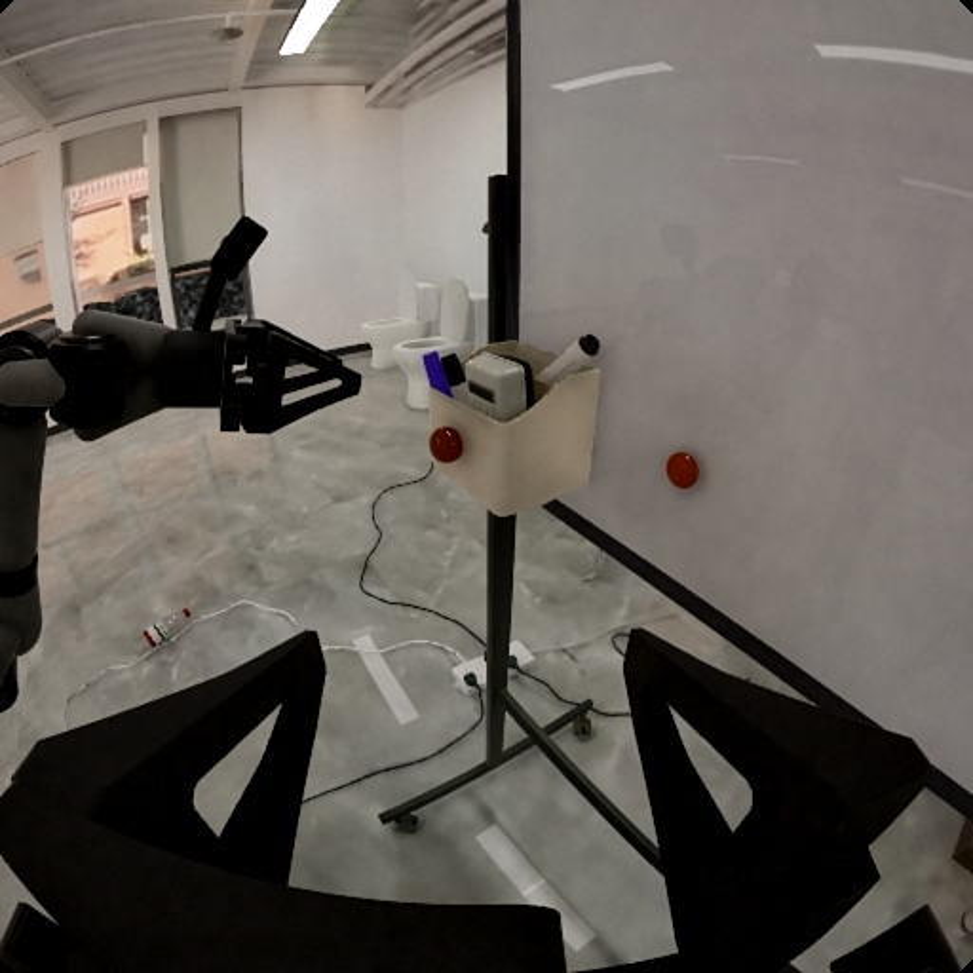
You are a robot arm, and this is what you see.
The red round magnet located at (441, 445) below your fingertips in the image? No.
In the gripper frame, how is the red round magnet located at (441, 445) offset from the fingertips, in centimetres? Move 2.8 cm left, 2.3 cm down and 26.6 cm forward.
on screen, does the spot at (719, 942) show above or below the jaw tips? The spot at (719, 942) appears below the jaw tips in the picture.
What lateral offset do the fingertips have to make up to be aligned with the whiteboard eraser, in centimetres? Maybe 1.7 cm right.
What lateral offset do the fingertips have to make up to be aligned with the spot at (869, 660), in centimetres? Maybe 25.3 cm right.
